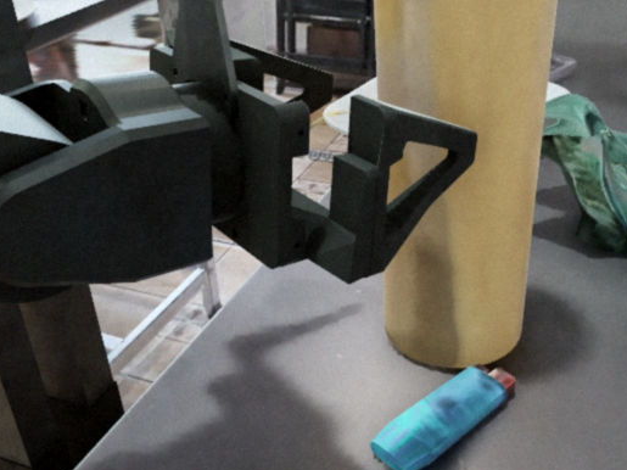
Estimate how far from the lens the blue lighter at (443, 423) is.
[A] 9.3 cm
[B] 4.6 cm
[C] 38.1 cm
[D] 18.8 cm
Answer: [C]
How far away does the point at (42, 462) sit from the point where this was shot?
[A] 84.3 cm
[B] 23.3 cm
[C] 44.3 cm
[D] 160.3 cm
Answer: [A]
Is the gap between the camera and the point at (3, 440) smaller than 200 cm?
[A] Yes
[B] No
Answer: [A]
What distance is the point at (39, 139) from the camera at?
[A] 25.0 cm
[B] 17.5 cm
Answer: [A]
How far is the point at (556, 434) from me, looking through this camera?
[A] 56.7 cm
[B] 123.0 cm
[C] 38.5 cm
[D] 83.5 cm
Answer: [C]
